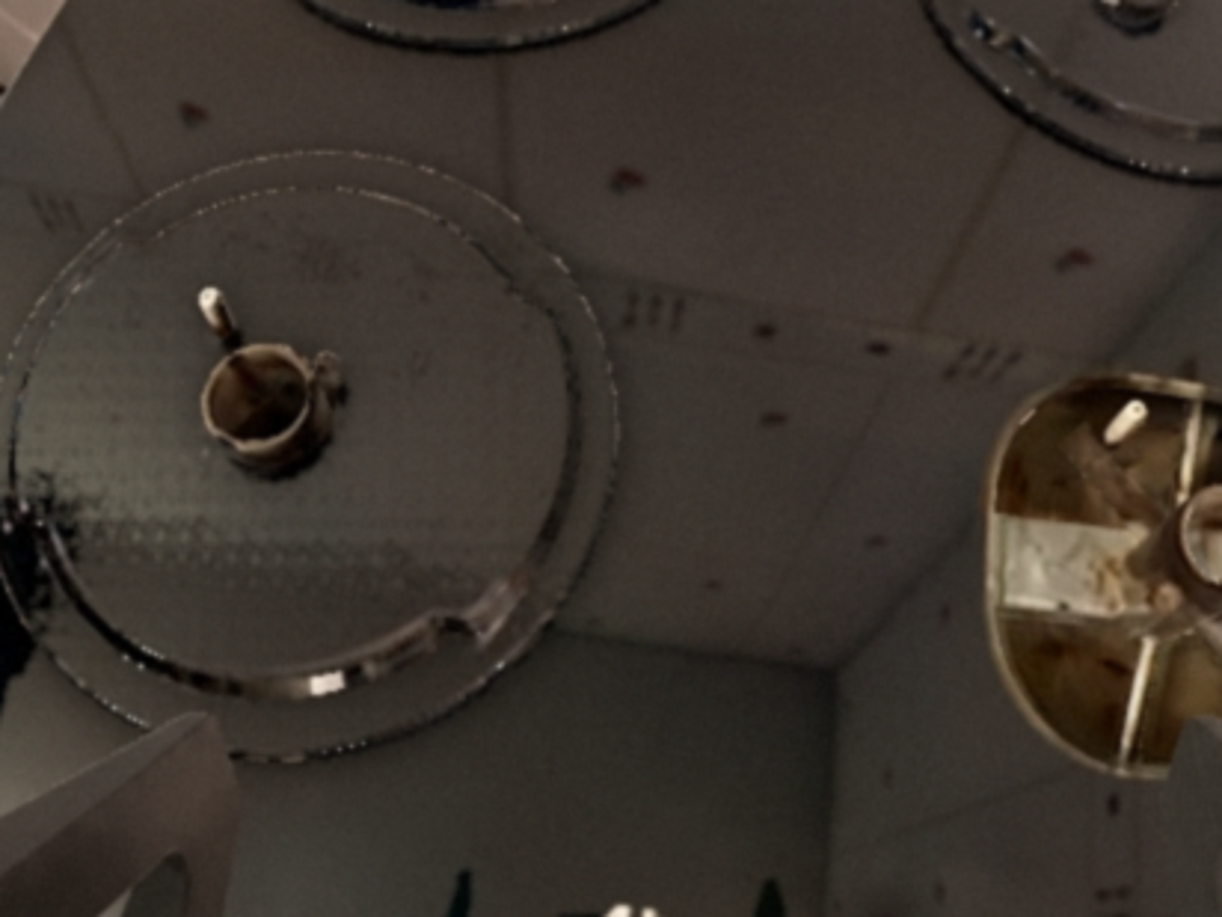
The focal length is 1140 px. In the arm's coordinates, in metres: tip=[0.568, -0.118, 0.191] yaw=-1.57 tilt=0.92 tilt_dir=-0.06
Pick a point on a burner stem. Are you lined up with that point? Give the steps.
Burner stem: pixel (1173, 597)
Where the gripper would land if lowered vertically: (646, 863)
Gap right in the image ~ 0.127 m
Gap up in the image ~ 0.059 m
Image right, in the arm's axes = (cos(yaw), sin(yaw)) = (cos(-1.57), sin(-1.57)) = (0.001, -1.000)
Image up, in the arm's axes = (-sin(yaw), cos(yaw)) = (1.000, 0.001)
Move = gap right * image right + gap up * image up = 0.127 * (0.001, -1.000) + 0.059 * (1.000, 0.001) = (0.059, -0.127) m
New position = tip + move = (0.568, -0.118) + (0.059, -0.127) = (0.627, -0.245) m
Distance to move = sqrt(0.059**2 + (-0.127)**2) = 0.140 m
Lined up (within 0.02 m)? 0.140 >= 0.02, so no
